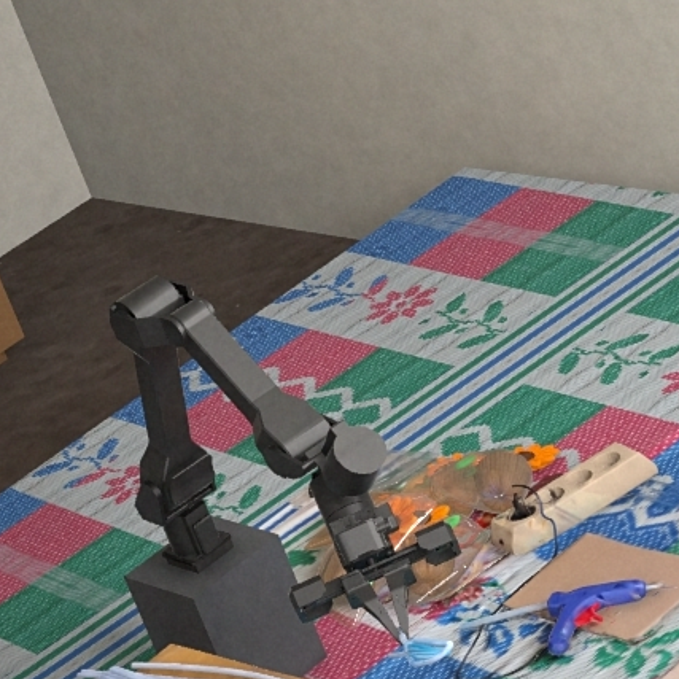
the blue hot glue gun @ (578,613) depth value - 352 cm
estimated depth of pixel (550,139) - 476 cm
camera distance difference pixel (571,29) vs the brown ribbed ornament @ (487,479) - 79 cm
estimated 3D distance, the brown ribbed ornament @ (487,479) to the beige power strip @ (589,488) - 13 cm
